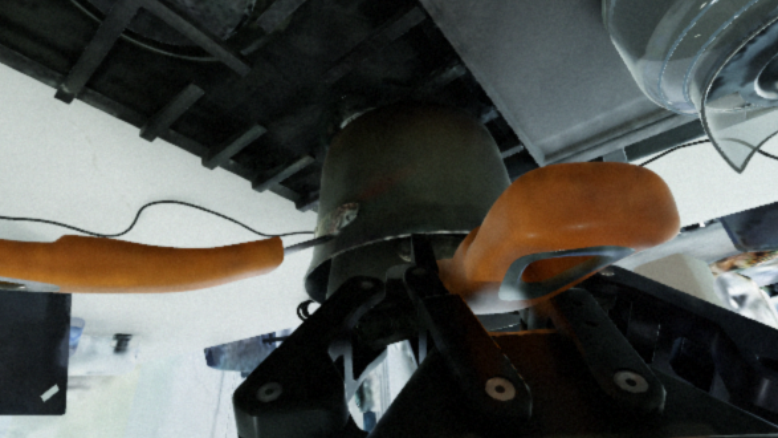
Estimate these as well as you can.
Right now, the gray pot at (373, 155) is 12cm from the gripper tips.
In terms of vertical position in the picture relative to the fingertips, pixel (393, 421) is further down.
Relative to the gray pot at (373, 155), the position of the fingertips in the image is lower.
